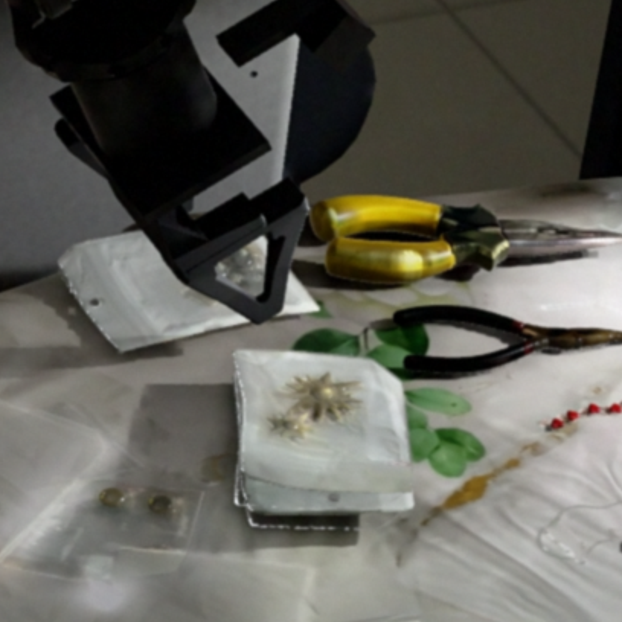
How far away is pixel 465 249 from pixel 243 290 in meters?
0.137

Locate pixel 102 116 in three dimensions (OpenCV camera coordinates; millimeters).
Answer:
(-91, -85, 1516)

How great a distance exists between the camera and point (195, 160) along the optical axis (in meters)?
1.526

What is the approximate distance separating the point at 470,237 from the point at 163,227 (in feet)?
0.650

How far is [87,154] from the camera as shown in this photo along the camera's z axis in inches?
63.30

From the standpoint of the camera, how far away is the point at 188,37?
151.6 centimetres

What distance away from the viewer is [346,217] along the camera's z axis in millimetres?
1667

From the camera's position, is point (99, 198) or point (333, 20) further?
point (99, 198)

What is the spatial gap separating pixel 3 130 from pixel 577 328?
0.299 m

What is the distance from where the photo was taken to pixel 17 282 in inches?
68.94

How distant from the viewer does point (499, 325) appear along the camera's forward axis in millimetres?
1629

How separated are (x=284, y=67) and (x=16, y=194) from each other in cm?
14.8

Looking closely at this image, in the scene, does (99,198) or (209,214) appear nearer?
(209,214)

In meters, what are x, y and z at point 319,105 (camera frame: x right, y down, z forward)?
(0.006, -0.139, 2.336)

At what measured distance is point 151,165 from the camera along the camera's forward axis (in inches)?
60.31

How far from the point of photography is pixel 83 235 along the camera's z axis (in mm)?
1745
